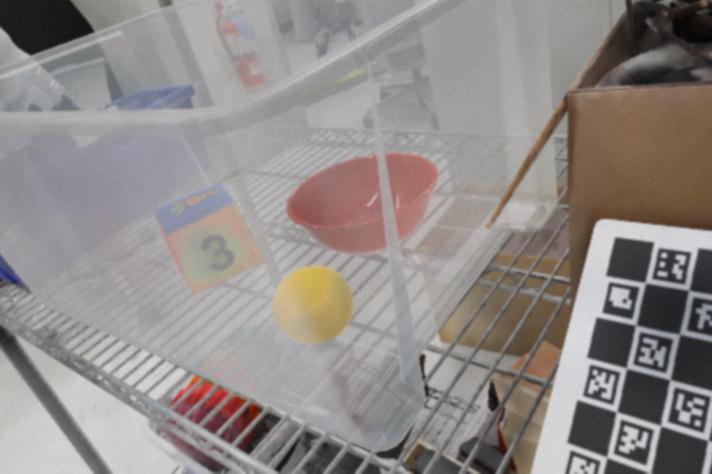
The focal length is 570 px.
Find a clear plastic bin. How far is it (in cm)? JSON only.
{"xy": [162, 149], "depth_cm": 27.6}
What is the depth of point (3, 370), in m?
1.876
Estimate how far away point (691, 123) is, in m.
0.267
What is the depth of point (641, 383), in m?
0.269
